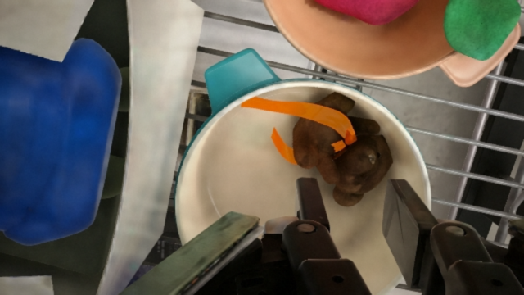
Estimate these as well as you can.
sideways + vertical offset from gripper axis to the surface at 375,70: Right 25 mm, up 37 mm.
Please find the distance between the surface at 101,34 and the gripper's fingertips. 118 mm.
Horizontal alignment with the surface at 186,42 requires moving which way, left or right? Left.
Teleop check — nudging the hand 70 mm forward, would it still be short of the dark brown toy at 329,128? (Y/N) Y.
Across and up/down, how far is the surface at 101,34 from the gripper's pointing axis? Left 97 mm, up 58 mm.
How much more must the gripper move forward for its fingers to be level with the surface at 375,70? 82 mm.
